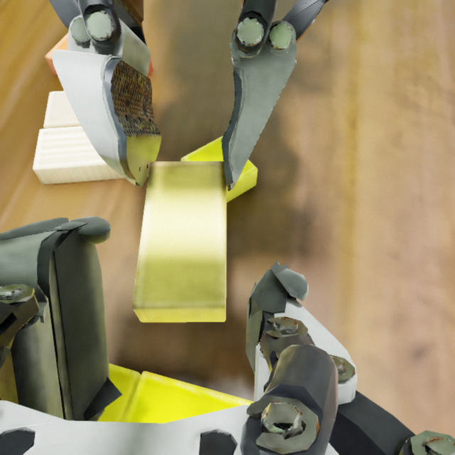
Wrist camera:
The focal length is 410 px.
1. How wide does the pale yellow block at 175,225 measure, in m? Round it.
about 0.03 meters
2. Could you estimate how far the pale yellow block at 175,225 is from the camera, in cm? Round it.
about 14 centimeters
